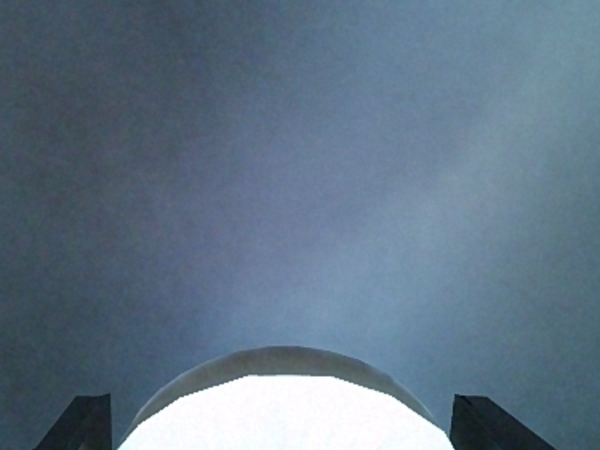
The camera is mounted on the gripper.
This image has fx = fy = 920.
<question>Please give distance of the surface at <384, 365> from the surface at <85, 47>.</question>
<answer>0.115 m or so.</answer>
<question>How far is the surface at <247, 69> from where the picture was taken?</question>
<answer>Roughly 0.209 m from the viewpoint.</answer>
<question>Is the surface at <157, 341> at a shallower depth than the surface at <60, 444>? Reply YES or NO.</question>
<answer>NO</answer>
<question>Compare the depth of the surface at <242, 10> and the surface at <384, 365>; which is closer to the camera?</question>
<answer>The surface at <242, 10>, I think.</answer>
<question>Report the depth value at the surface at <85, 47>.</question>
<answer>0.206 m.</answer>
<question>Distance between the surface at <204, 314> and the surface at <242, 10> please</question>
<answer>My estimate is 0.083 m.</answer>
